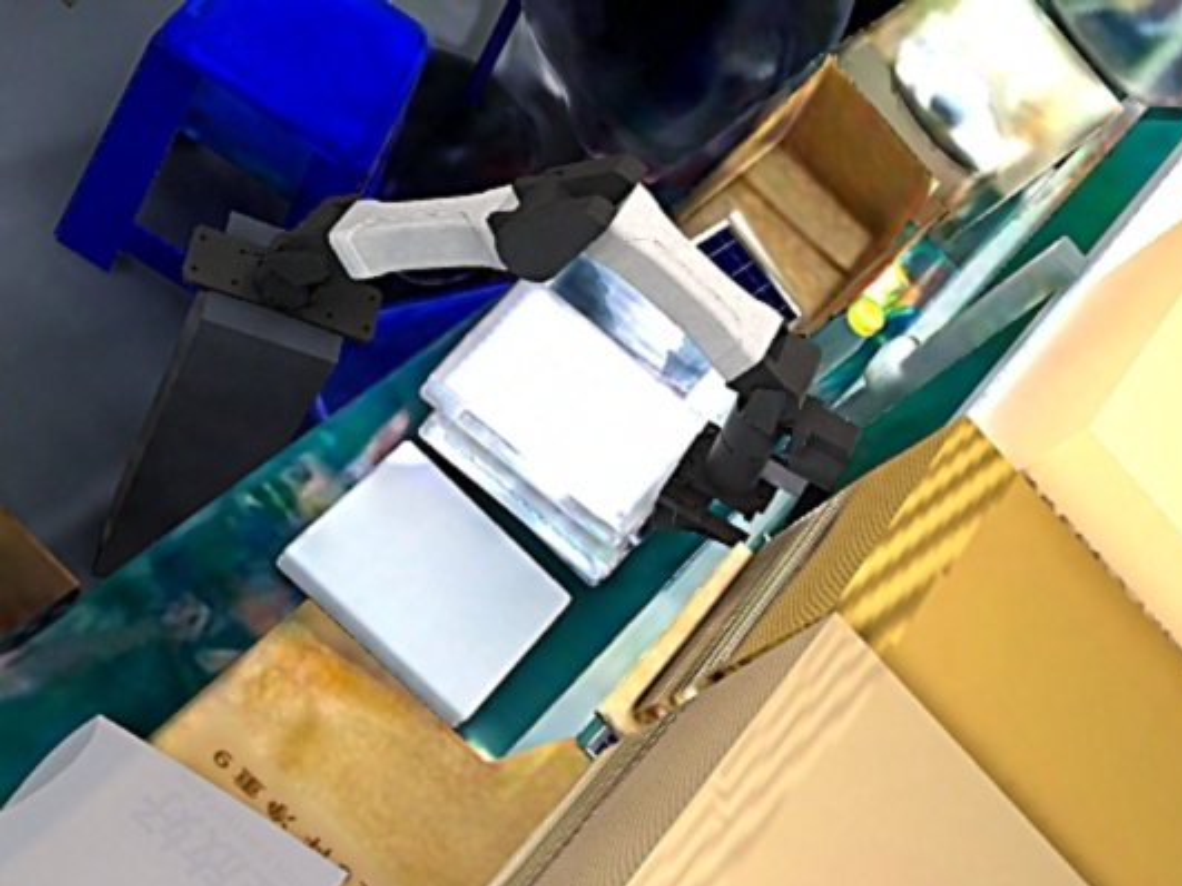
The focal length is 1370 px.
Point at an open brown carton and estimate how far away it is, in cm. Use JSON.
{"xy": [806, 154], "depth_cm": 193.2}
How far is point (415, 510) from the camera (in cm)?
137.1
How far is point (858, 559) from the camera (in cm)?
81.6
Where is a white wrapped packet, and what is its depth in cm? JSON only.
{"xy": [564, 366], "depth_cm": 142.6}
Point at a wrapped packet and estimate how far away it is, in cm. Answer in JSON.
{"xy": [575, 537], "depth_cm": 140.6}
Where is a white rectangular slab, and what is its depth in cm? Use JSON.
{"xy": [417, 566], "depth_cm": 134.8}
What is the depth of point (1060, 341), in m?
1.211
